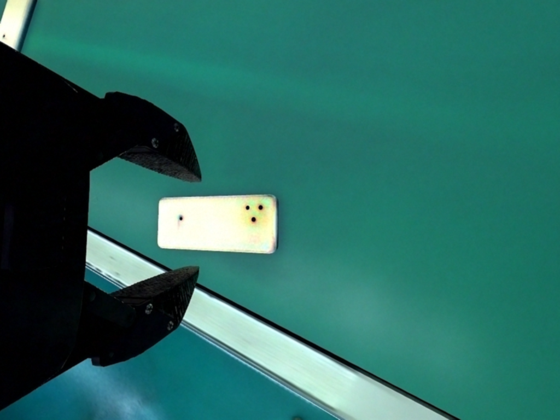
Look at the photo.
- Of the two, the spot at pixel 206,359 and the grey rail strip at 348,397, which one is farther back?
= spot at pixel 206,359
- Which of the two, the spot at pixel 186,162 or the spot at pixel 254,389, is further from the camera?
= spot at pixel 254,389
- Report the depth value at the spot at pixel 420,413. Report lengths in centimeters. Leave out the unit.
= 16.1
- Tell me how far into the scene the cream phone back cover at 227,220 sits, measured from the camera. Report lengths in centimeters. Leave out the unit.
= 20.6
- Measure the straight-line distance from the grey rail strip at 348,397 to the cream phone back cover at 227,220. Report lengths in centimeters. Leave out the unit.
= 16.7
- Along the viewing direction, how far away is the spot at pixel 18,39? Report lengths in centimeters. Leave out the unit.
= 31.8
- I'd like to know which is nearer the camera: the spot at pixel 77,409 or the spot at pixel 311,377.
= spot at pixel 311,377
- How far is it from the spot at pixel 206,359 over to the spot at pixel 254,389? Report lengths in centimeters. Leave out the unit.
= 5.0
